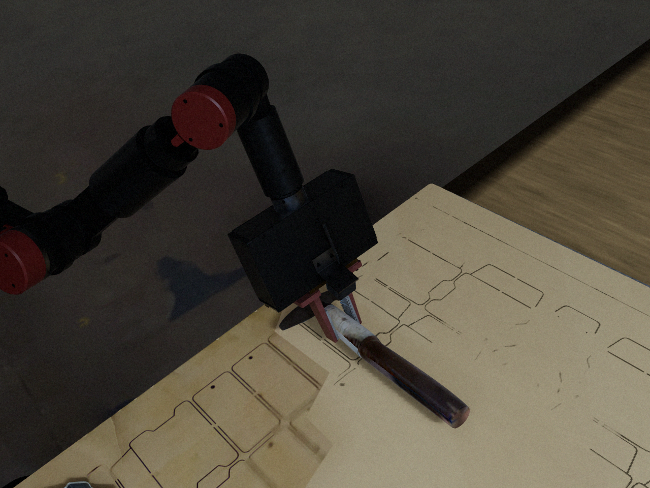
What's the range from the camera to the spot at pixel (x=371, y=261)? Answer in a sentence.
The z-distance from the camera to the spot at pixel (x=371, y=261) is 932 mm.
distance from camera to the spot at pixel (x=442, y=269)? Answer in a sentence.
From the lens, the spot at pixel (x=442, y=269) is about 899 mm away.
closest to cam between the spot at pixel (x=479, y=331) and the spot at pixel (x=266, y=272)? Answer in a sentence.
Of the spot at pixel (x=479, y=331) and the spot at pixel (x=266, y=272), the lower depth value goes to the spot at pixel (x=266, y=272).
